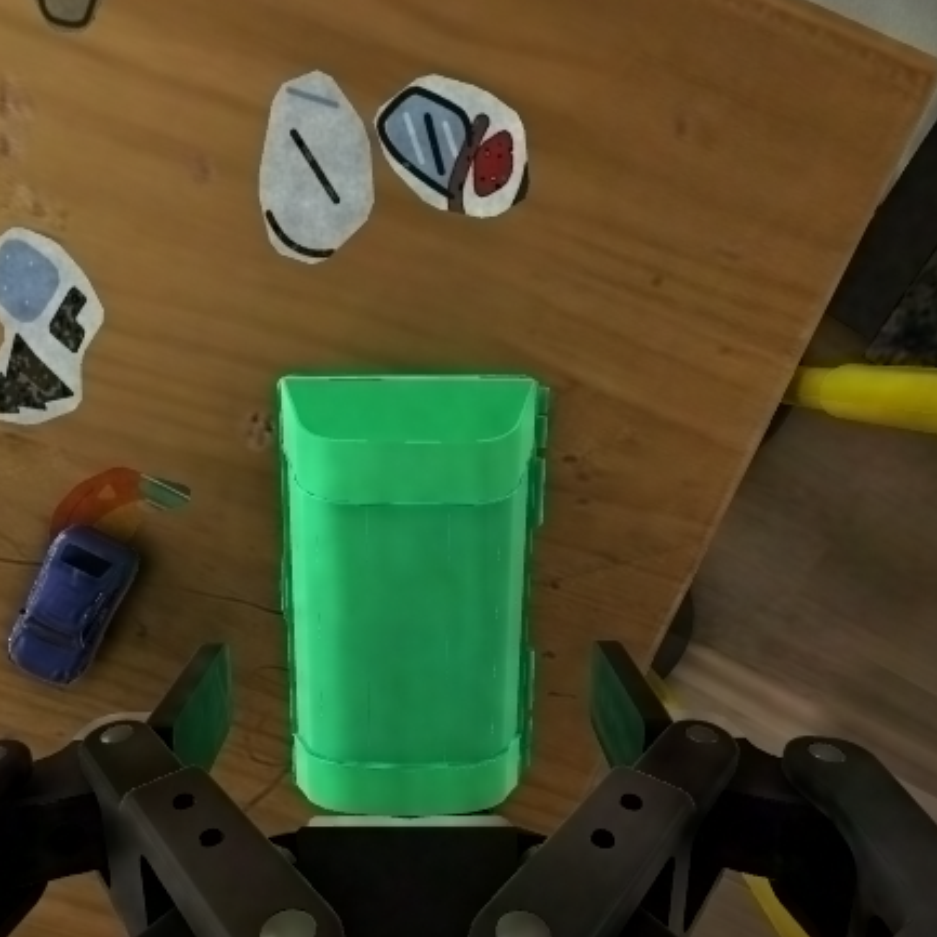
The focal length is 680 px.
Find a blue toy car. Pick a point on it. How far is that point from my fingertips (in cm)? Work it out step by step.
Where the fingertips would meet: at (410, 655), depth ≈ 17.5 cm
Blue toy car: at (85, 600), depth ≈ 26.4 cm
Ahead = object depth - fingertip depth = 26.4 - 17.5 = 8.9 cm
Right of the fingertips ≈ -12.7 cm
Down from the fingertips ≈ 0.0 cm
Straight-line distance = sqrt(ahead^2 + right^2 + down^2) = sqrt(8.9^2 + (-12.7)^2 + 0.0^2) = 15.5 cm
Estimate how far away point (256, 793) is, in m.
0.310
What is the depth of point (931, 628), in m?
1.296
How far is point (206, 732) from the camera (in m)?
0.143
